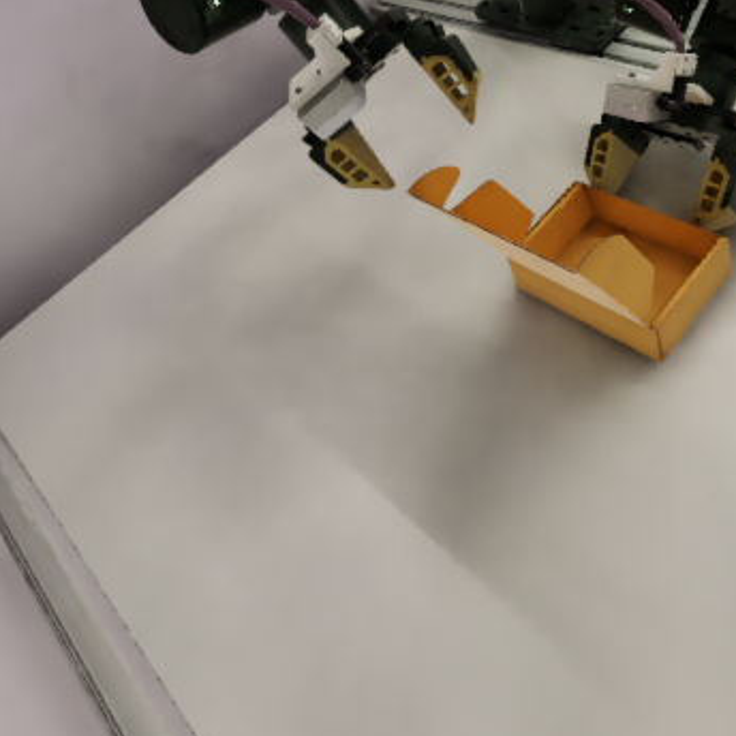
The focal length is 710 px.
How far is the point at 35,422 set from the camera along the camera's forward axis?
0.76 meters

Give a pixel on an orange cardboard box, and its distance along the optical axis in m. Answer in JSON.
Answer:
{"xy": [670, 268], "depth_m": 0.552}

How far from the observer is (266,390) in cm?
66.1

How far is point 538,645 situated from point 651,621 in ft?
0.23

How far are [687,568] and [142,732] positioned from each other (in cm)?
38.9

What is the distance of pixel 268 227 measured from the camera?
79.1cm

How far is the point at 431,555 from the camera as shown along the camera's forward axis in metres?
0.52

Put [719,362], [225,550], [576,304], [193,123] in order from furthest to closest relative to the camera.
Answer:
[193,123], [225,550], [576,304], [719,362]

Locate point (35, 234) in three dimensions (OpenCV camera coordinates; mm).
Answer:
(-385, -165, 896)

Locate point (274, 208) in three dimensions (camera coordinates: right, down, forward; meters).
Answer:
(-0.101, -0.183, 0.806)

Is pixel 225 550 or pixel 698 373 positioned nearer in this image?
pixel 698 373

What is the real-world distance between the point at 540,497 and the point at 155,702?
308 mm

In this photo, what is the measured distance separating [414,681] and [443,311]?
290 millimetres

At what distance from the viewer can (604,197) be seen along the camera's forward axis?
1.899 feet

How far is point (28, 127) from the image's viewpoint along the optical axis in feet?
2.72

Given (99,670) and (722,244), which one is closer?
(722,244)

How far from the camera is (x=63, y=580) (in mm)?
663

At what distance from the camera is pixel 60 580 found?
0.66 metres
